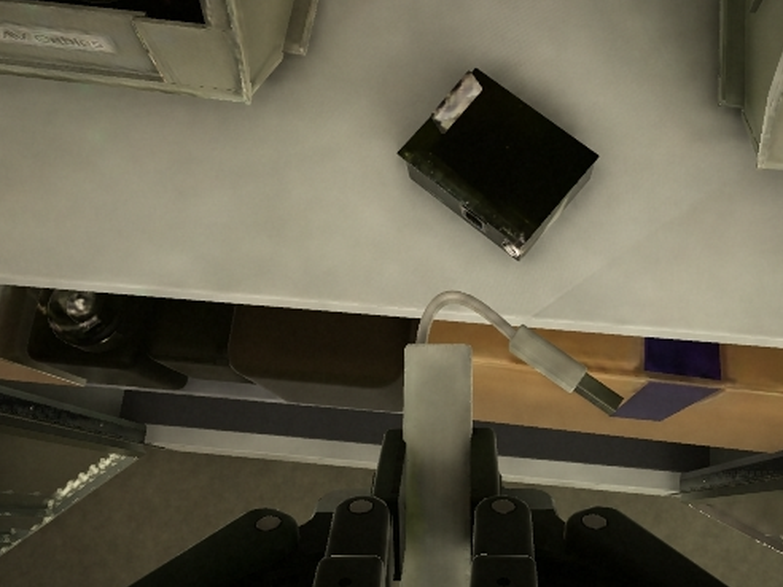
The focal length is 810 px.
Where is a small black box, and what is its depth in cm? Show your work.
Position in the image: (532, 161)
Edge pixels: (432, 112), (562, 211)
Apparent span = sqrt((562 - 432)**2 + (211 - 112)**2) = 163 px
Actual span ~ 8.2 cm
Depth = focal length * actual span / apparent span = 810 * 8.2 / 163 = 40.7 cm
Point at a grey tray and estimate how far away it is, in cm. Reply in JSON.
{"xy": [252, 2], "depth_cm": 39.7}
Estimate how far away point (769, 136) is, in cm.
35.5
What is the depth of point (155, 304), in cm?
73.2
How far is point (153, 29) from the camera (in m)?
0.362
